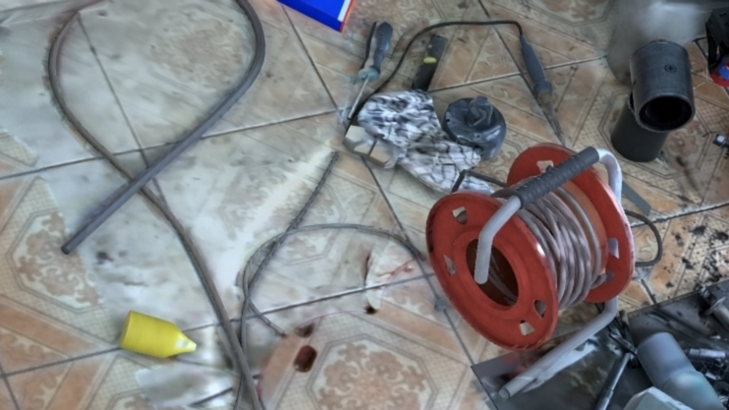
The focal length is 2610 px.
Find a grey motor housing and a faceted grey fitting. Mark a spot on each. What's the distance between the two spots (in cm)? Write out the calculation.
Grey motor housing: at (650, 79), depth: about 365.9 cm
Faceted grey fitting: at (355, 141), depth: about 362.5 cm
Offset in the image plane: about 42.3 cm
Depth offset = 365.9 - 362.5 = 3.4 cm
Distance = sqrt(offset in the image plane^2 + depth offset^2) = sqrt(42.3^2 + 3.4^2) = 42.4 cm
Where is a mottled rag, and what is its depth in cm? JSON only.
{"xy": [434, 169], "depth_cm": 363.6}
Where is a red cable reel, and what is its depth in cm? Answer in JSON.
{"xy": [496, 250], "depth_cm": 349.1}
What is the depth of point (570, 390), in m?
3.49
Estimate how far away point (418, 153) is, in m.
3.65
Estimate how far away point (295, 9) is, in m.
3.79
